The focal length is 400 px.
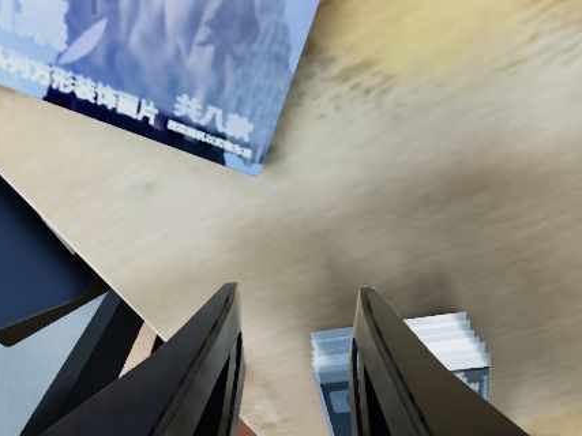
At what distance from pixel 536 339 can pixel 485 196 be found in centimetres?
9.5

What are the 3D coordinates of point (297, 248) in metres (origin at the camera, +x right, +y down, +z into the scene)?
(0.003, 0.014, 0.184)

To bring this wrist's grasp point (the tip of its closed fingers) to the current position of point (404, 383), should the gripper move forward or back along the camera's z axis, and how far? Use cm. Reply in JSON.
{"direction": "back", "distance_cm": 4.0}

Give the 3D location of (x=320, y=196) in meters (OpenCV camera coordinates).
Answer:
(0.013, -0.009, 0.171)

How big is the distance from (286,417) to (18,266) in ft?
1.637

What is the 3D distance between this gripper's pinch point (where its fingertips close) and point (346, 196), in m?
0.081

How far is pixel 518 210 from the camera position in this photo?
17.3 centimetres

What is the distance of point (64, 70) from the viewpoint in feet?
0.404

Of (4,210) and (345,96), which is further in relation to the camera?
(4,210)

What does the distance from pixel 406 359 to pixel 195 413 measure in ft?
0.114

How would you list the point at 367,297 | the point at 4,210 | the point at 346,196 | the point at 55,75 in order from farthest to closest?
the point at 4,210 > the point at 346,196 > the point at 55,75 > the point at 367,297

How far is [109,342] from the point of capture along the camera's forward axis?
425 mm

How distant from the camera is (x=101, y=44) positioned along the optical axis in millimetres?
118

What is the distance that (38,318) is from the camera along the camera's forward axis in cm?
120.9

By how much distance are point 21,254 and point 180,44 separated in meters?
0.560

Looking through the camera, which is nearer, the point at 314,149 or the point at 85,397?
the point at 314,149

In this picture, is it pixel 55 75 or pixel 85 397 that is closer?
pixel 55 75

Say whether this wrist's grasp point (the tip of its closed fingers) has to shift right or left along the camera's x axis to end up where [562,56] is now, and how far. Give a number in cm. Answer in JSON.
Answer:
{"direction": "right", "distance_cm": 9.3}

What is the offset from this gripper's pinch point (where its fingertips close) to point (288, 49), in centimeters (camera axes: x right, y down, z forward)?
(-0.2, -7.2, 1.8)

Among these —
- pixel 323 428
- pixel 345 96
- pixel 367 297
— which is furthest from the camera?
pixel 323 428

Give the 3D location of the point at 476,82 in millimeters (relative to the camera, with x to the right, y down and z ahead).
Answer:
(67, -49, 147)

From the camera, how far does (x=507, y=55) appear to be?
142mm

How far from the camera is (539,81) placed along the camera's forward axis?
5.76 inches

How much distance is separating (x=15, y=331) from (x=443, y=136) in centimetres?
148.8

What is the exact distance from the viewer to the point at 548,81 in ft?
0.480

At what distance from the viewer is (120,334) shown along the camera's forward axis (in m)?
0.444

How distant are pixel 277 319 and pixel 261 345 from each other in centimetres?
2.1
